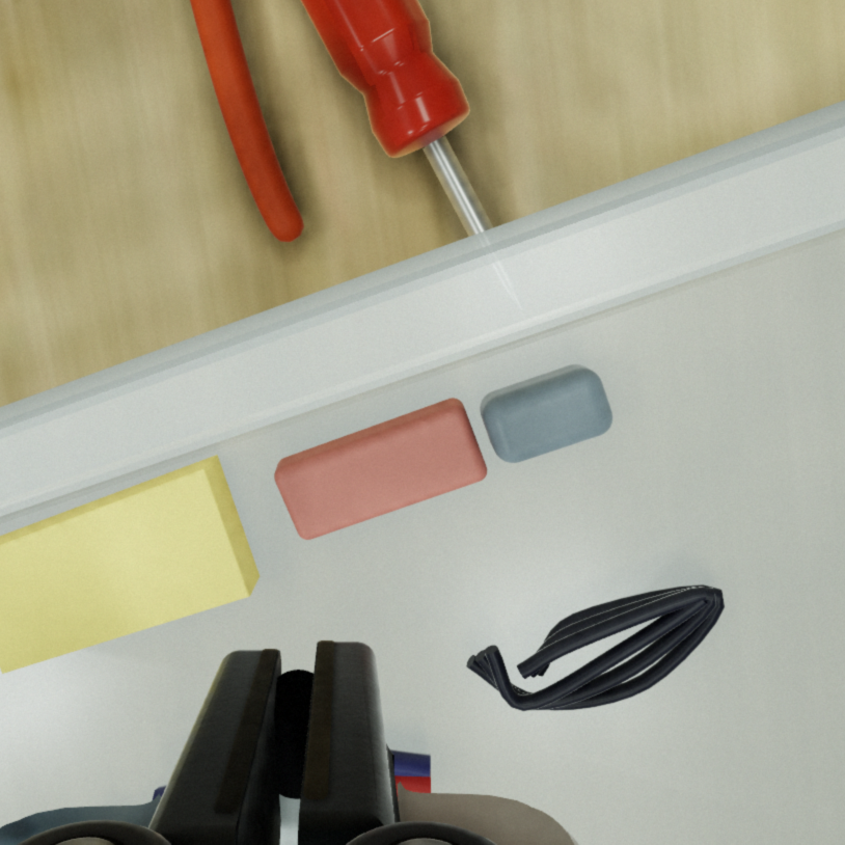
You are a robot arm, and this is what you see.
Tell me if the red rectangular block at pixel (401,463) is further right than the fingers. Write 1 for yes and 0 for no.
1
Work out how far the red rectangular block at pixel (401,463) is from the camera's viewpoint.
Approx. 19.8cm.
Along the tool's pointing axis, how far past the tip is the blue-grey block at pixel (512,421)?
Approx. 10.4cm.
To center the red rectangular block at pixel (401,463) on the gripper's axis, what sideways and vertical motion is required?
Right: 2.0cm / up: 1.9cm.
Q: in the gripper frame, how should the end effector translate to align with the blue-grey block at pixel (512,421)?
Right: 4.7cm / up: 3.0cm.
